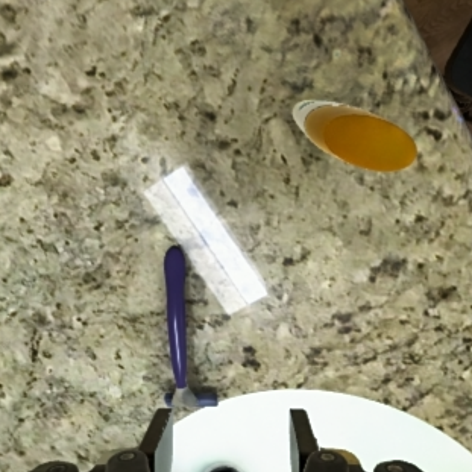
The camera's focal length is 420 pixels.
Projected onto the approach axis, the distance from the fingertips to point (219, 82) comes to 0.069 m.
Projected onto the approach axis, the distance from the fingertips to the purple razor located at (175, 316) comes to 0.105 m.
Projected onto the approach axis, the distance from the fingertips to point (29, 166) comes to 0.091 m.
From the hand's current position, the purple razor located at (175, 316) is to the left.
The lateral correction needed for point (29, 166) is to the left.
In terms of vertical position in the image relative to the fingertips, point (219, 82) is further up.
